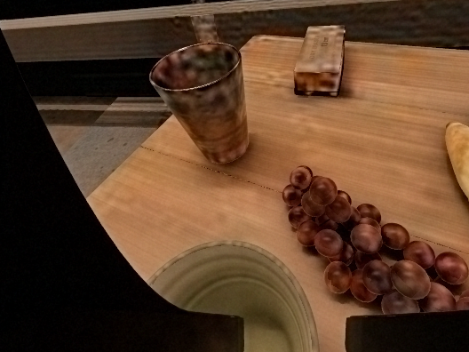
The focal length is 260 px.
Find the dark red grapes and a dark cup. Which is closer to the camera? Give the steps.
Dark red grapes: at (366, 279), depth ≈ 14.6 cm
Dark cup: at (218, 75), depth ≈ 24.9 cm
Comparison: 14.6 < 24.9
Closer: dark red grapes
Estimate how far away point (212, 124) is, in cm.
21.1
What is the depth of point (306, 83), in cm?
30.7
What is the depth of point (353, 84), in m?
0.324
